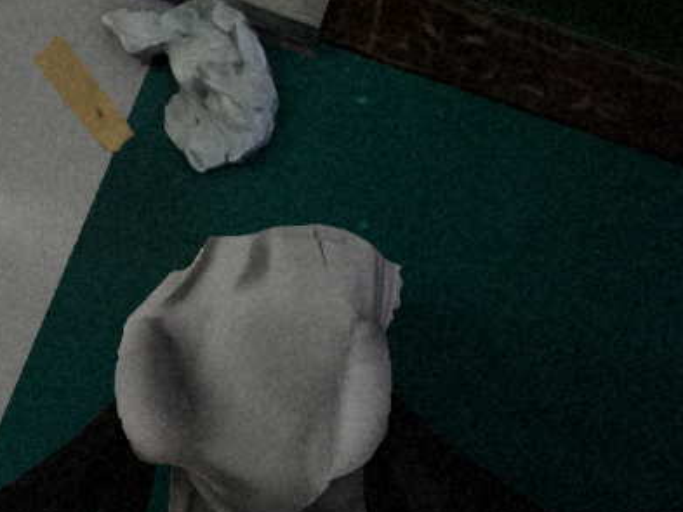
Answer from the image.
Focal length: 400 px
1. Depth to the white cloth at 195,374, please.
approx. 3 inches
2. Depth of point 503,386 from the viewer?
approx. 9 inches
3. Estimate how far point 503,386 lies from the white cloth at 195,374 in the physical scene.
approx. 7 inches
4. Let me know the depth of the crumpled white tissue at 242,106.
approx. 7 inches
5. Let me know whether point 355,37 is farther from the camera than 6.5 inches. Reply YES or NO.
YES
6. How much extra depth does point 659,483 have over point 152,353?
approx. 7 inches
